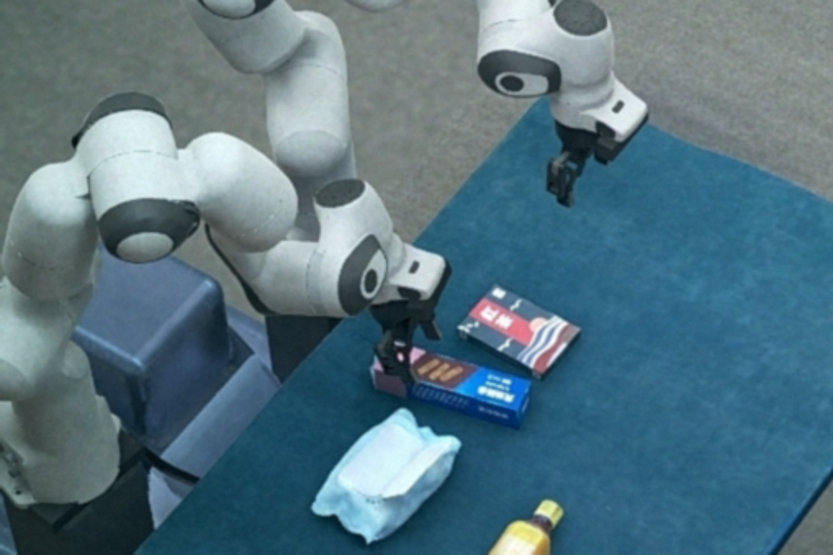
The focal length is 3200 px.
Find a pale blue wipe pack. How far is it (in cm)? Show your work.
Location: (383, 470)
Edge pixels: (351, 447), (420, 504)
Apparent span = sqrt((420 - 351)^2 + (504 - 447)^2) = 89 px
Actual span: about 12.1 cm
Distance = focal length * actual span / apparent span = 3200 * 12.1 / 89 = 435.1 cm
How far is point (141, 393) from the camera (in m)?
4.483
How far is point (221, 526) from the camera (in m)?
4.308
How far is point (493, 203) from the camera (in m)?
4.672
